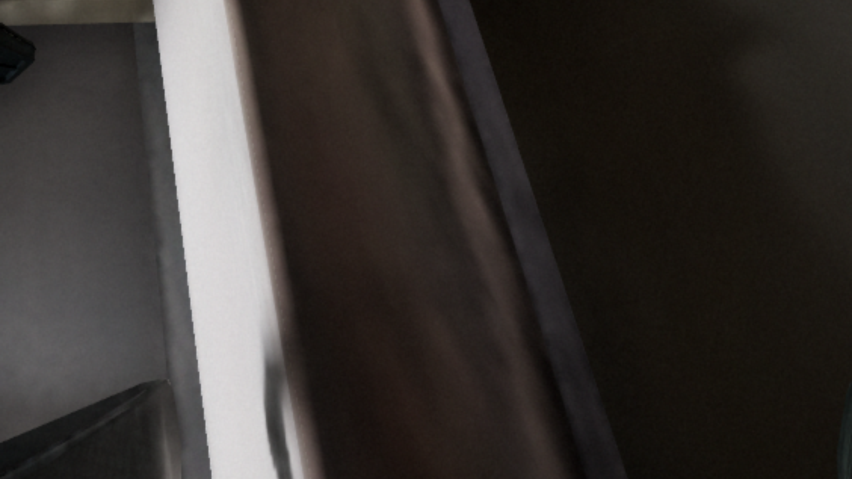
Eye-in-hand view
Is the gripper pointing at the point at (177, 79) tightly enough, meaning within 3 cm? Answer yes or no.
no
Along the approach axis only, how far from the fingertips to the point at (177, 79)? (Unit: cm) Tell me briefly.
Approximately 8.7 cm.
